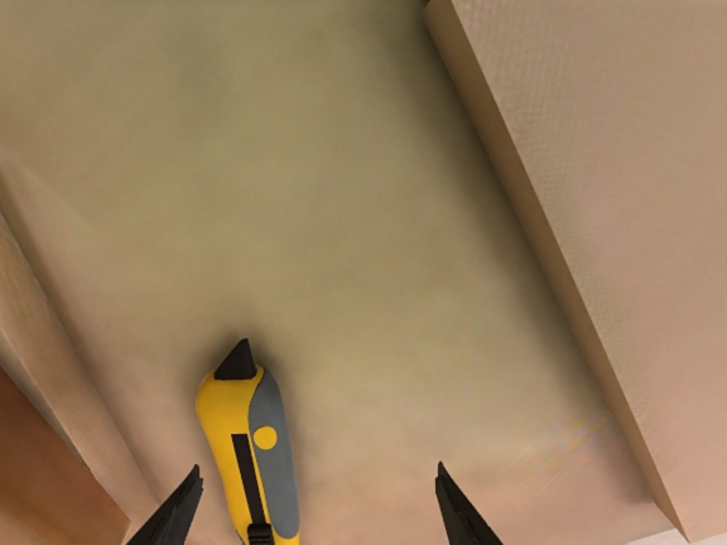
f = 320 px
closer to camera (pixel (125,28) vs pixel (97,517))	pixel (125,28)
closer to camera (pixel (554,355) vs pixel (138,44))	pixel (138,44)
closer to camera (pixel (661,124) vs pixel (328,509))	pixel (661,124)
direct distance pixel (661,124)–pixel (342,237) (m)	0.084
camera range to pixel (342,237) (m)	0.105
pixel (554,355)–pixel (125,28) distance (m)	0.177
